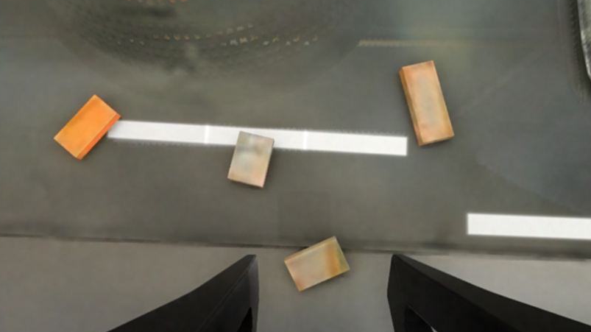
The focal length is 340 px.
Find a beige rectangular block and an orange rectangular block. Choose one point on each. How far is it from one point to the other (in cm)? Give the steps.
Beige rectangular block: pixel (316, 267), depth ≈ 11.6 cm
Orange rectangular block: pixel (90, 124), depth ≈ 11.9 cm
Offset in the image plane ≈ 9.4 cm
Depth offset = 11.9 - 11.6 = 0.3 cm
Distance = √(offset in the image plane² + depth offset²) = √(9.4² + 0.3²) = 9.4 cm
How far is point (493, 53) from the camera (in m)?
0.126
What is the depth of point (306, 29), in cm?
12.7
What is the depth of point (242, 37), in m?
0.126
